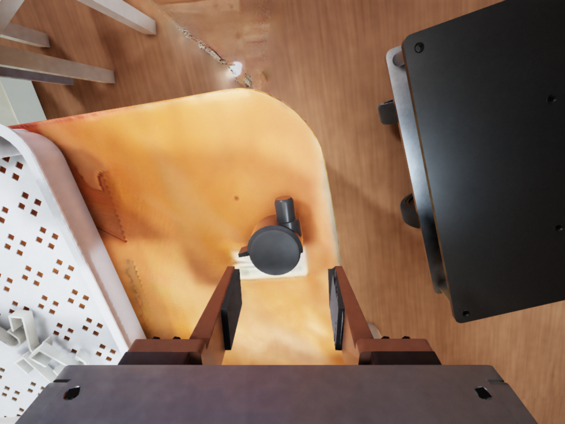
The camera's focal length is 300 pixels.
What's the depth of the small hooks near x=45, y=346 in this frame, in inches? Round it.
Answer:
10 in
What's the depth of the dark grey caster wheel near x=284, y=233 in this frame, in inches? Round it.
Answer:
8 in
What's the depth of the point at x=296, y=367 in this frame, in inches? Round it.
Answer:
4 in
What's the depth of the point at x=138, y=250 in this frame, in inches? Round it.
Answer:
9 in
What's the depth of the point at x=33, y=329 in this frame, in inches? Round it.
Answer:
10 in
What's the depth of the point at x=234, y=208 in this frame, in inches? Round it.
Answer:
9 in
